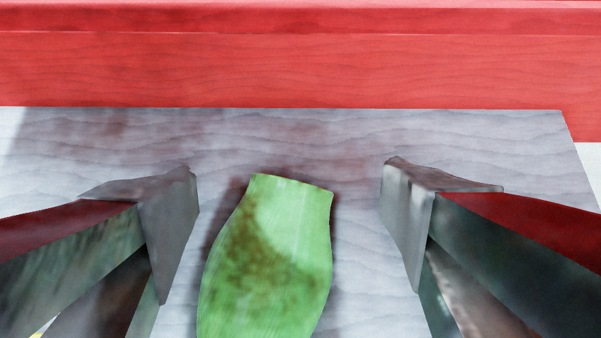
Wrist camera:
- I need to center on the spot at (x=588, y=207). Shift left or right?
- right
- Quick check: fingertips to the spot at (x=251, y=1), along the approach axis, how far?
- 2.9 centimeters
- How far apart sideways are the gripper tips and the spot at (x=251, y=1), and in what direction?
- left 1.1 centimeters
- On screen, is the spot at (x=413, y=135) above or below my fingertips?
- above
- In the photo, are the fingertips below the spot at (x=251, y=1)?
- yes
